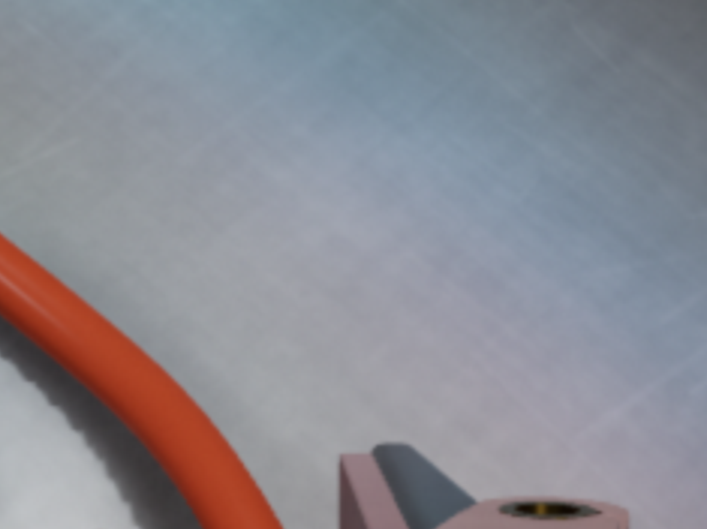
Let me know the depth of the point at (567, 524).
The camera is 0.120 metres from the point at (567, 524).

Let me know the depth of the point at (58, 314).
The camera is 0.207 metres from the point at (58, 314).

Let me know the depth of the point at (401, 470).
The camera is 0.172 metres from the point at (401, 470).

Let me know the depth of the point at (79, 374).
The camera is 0.206 metres from the point at (79, 374).

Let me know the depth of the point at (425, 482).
The camera is 0.165 metres from the point at (425, 482).

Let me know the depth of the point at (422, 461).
The camera is 0.177 metres from the point at (422, 461).

